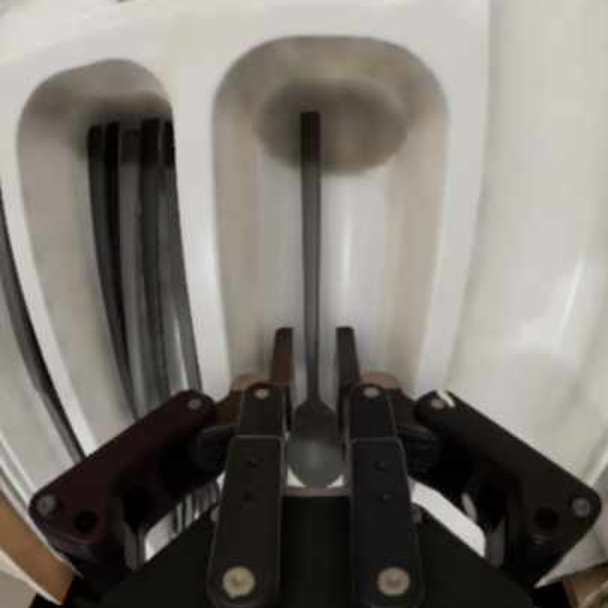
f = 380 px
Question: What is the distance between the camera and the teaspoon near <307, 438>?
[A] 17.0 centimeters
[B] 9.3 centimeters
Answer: A

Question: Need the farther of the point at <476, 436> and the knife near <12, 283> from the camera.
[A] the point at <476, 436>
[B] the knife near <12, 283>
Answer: B

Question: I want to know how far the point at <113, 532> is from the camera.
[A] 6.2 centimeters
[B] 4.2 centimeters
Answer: A

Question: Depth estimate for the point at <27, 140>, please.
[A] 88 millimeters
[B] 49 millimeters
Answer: A

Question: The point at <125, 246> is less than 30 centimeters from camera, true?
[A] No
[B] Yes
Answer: B

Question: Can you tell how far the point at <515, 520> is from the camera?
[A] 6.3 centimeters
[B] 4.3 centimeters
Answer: A

